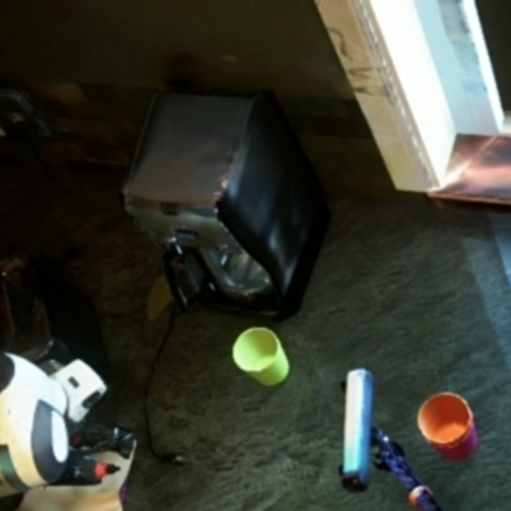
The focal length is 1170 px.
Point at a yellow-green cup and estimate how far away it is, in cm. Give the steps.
Location: (256, 359)
Edges: (241, 335), (284, 377)
Apparent span = √((284 − 241)² + (377 − 335)²) = 60 px
Real span ≈ 9.6 cm
Distance = focal length × real span ÷ apparent span = 1170 × 9.6 ÷ 60 = 187.2 cm
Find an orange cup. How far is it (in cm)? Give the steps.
Location: (445, 420)
Edges: (427, 438), (463, 401)
Apparent span = √((463 − 427)² + (438 − 401)²) = 52 px
Real span ≈ 7.8 cm
Distance = focal length × real span ÷ apparent span = 1170 × 7.8 ÷ 52 = 175.5 cm
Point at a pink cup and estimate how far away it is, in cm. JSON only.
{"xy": [464, 452], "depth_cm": 172.1}
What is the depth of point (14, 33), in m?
1.828
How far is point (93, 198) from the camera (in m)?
2.179
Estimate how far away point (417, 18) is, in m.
1.658
